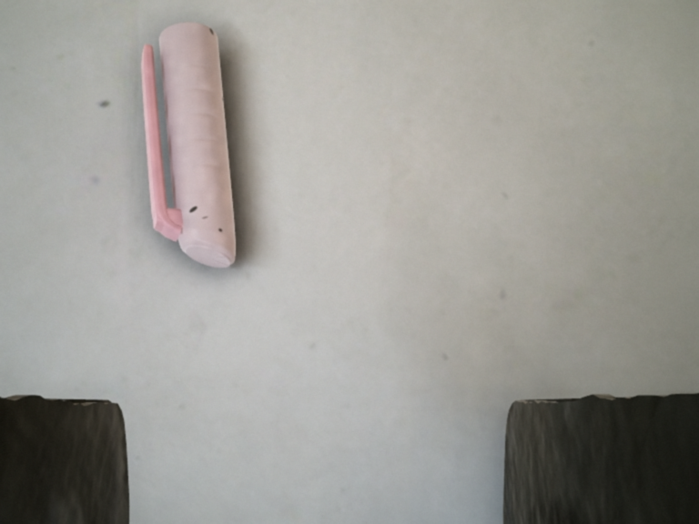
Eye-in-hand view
lateral delta fingertips to the pink pen cap near <198, 77>
Answer:
Maybe 3.0 cm to the left.
what correction lines the end effector up with the point at <480, 57>? horizontal and vertical
Answer:
Go 3.6 cm to the right and 5.4 cm up.
How far in front of the end effector tip, along its axis, is the pink pen cap near <198, 77>?
Answer:
I'd say 9.2 cm.
Approach-axis distance from fingertips to the point at <603, 362>, please.
Answer:
Around 7.8 cm forward.
How far into the scene is the point at <228, 356>, counting from the camera?
Answer:
15.7 cm from the camera.
